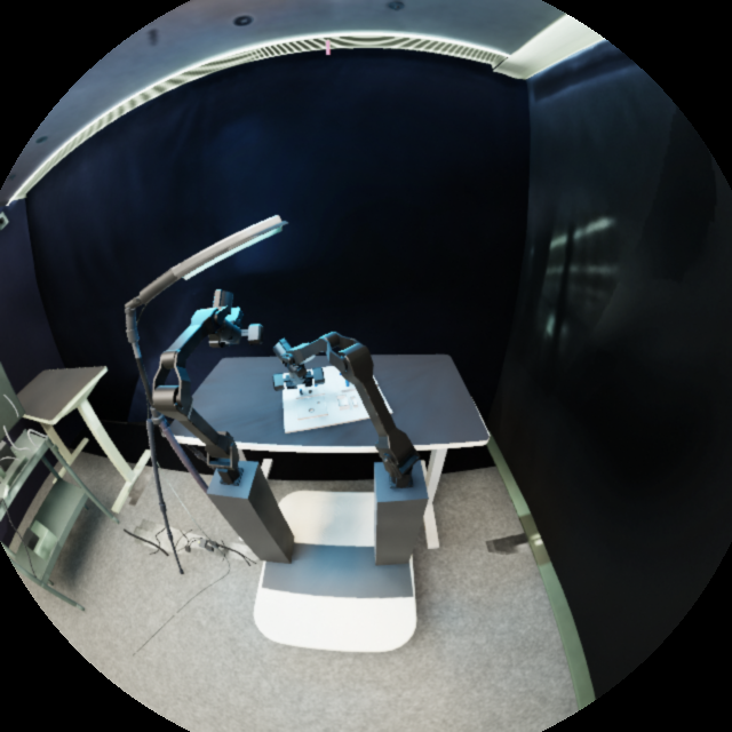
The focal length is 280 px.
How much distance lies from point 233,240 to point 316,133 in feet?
3.002

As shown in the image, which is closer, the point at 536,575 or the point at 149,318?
the point at 536,575

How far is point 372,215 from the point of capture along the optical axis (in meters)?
1.331

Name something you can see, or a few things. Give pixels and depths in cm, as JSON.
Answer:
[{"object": "table", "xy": [71, 389], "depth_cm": 108.5}, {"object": "light stand", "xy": [148, 292], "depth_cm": 63.4}, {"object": "cart", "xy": [76, 492], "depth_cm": 93.7}]

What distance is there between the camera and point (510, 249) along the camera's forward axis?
1.410 m

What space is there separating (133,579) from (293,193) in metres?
2.418

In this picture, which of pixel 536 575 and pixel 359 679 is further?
pixel 536 575

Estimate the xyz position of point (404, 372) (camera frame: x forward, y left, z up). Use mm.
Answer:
(1224, -169, -28)

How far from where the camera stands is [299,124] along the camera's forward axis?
1035 millimetres

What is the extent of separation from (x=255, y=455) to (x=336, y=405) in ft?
3.989

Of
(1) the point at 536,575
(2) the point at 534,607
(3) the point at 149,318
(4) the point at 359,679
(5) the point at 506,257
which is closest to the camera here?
(4) the point at 359,679

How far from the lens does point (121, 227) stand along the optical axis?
1.195 meters

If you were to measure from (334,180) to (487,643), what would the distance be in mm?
2424

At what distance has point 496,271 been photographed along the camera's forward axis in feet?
4.870

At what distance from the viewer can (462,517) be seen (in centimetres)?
142.3

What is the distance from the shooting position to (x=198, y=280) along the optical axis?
1457 millimetres

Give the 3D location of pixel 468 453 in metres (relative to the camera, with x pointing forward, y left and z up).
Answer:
(1.860, -0.739, -0.632)

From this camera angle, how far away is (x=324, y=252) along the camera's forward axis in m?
1.424
